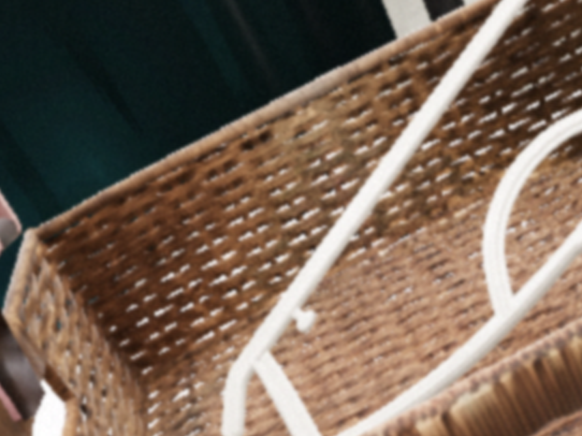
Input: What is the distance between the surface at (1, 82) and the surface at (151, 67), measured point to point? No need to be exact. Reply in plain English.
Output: A string stretched from the surface at (1, 82) to the surface at (151, 67) would measure 0.38 m.
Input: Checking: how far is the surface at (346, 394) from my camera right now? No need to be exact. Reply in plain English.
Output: The depth at the surface at (346, 394) is 0.39 m.
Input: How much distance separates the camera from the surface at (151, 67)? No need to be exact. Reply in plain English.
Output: Along the camera's viewing axis, the surface at (151, 67) is 2.08 m out.
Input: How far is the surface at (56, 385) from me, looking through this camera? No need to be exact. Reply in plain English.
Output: From where the picture was taken, the surface at (56, 385) is about 0.37 m away.
